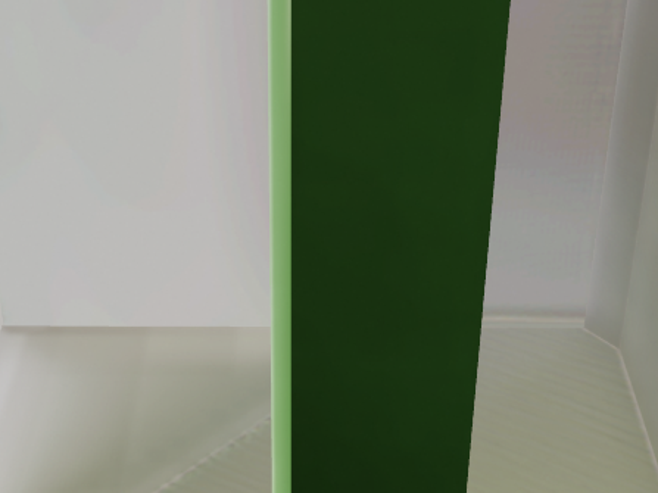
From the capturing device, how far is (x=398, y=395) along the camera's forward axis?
0.06 m

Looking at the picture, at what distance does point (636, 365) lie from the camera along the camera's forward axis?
0.52 metres

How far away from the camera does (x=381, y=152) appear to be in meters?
0.06

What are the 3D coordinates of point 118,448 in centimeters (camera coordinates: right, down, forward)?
(-8.0, 7.7, 49.5)

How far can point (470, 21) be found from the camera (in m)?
0.05

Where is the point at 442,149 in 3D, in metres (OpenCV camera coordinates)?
(0.005, -0.004, 0.056)

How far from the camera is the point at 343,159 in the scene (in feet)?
0.18

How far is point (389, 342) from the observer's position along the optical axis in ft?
0.20

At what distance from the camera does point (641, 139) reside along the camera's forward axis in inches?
19.83

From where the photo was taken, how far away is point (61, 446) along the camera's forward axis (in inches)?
19.52
